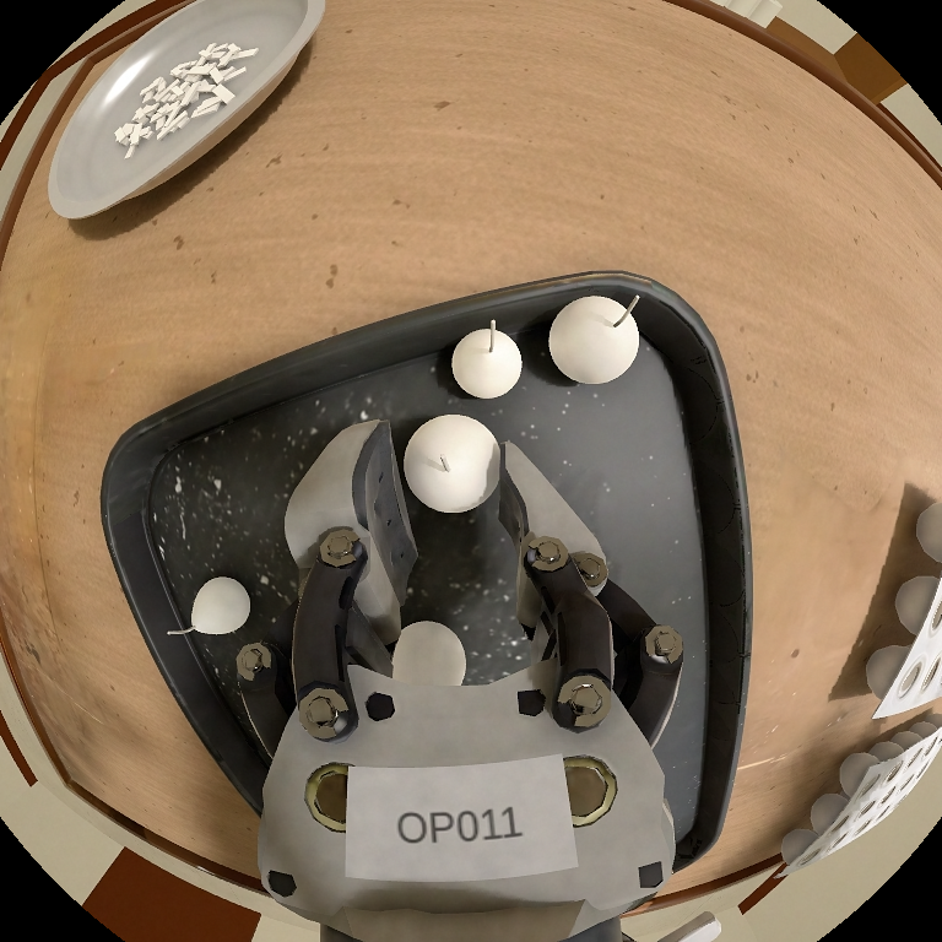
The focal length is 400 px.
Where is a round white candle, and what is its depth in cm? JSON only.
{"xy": [463, 448], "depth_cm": 11.1}
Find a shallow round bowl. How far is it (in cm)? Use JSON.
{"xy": [166, 162], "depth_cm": 11.0}
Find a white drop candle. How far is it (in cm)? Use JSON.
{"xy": [228, 601], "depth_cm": 14.1}
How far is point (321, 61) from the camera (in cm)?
13.4
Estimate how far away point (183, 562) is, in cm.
16.0
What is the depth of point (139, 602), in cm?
14.3
